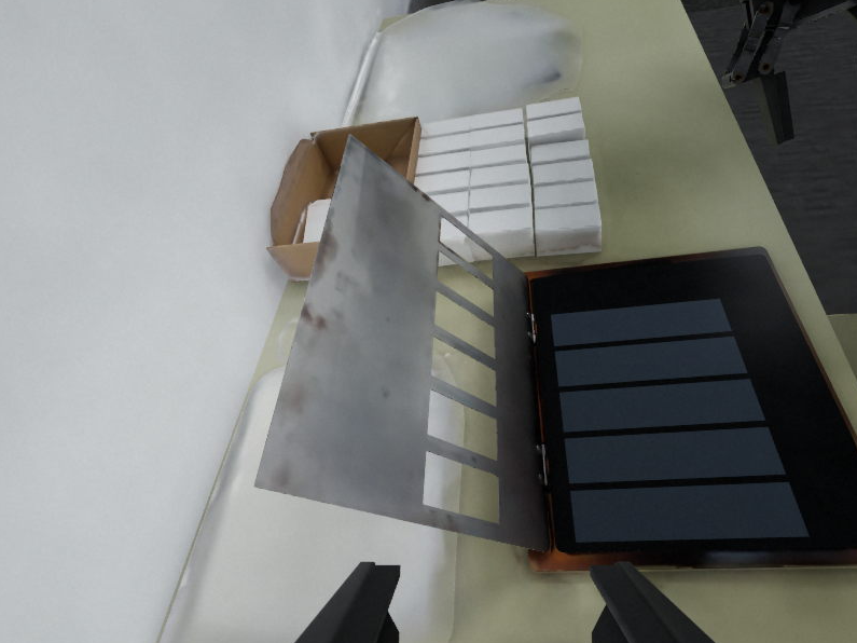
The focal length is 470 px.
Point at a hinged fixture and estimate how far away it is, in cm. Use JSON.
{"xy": [370, 393], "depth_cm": 29.7}
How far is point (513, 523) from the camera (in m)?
0.350
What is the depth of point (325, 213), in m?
0.639
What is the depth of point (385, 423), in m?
0.296
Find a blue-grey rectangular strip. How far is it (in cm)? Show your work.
Pixel: (688, 411)
Endpoints: (561, 411), (757, 399)
Span in pixels = sqrt((757 - 561)^2 + (411 - 399)^2) = 196 px
Actual span: about 17.1 cm
Depth = focal length * actual span / span in pixels = 470 * 17.1 / 196 = 41.0 cm
